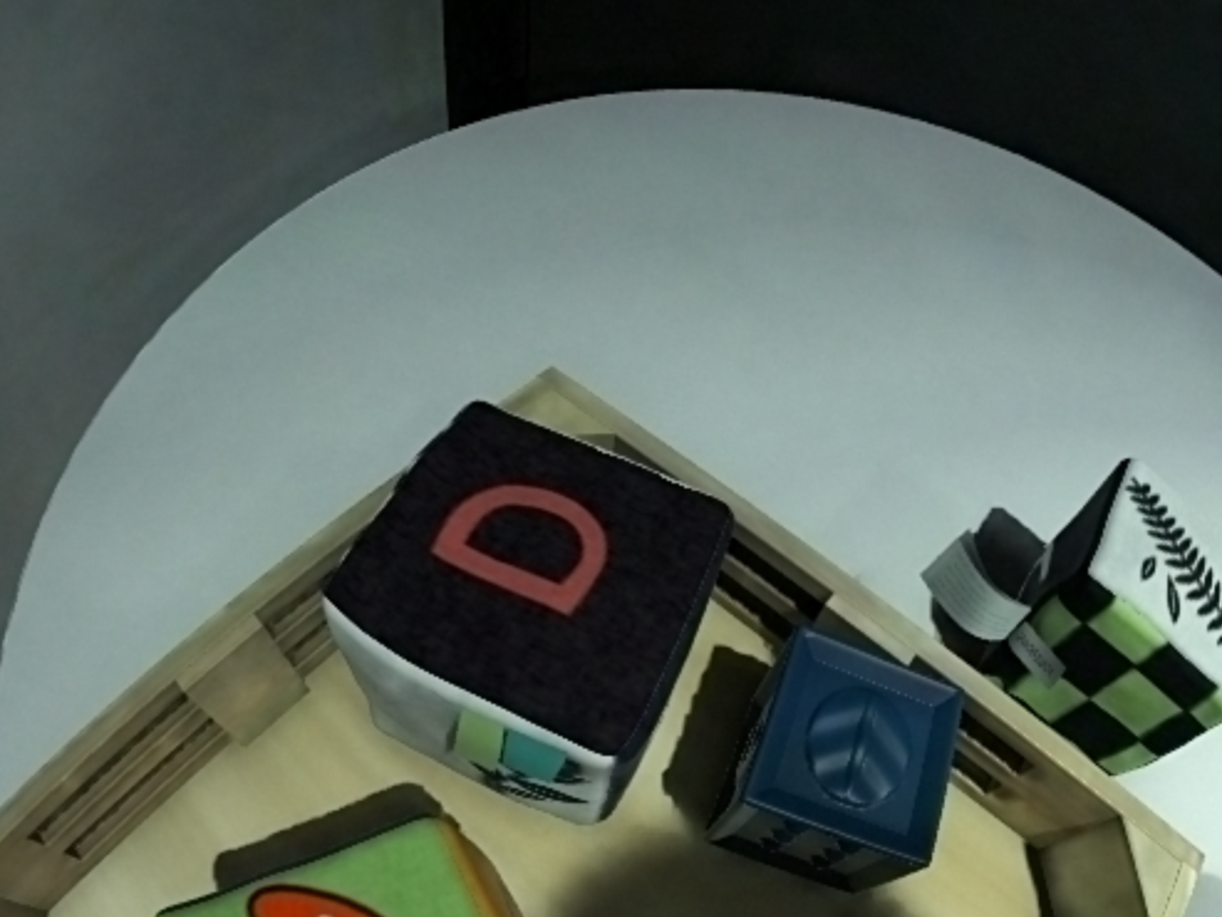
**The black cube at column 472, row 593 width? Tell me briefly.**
8.3 centimeters wide.

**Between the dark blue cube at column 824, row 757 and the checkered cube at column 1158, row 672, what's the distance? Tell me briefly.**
~12.0 centimeters

